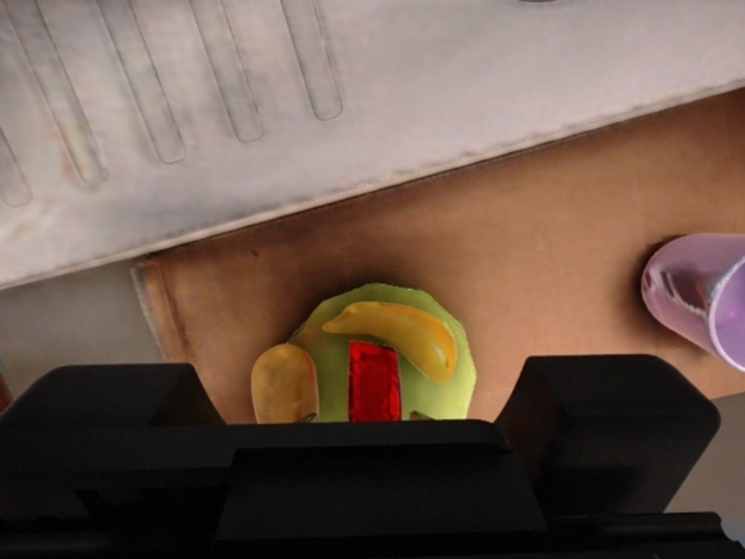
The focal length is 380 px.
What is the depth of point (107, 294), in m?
0.152
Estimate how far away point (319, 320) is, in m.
0.180
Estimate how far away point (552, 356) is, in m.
0.052
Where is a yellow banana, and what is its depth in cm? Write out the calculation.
Position in the image: (419, 326)
Edges: (345, 307), (456, 358)
Size in the image = sqrt((456 - 345)^2 + (358 - 307)^2) = 122 px
Real size: about 5.4 cm
Depth = focal length * real size / size in the image = 380 * 5.4 / 122 = 16.8 cm
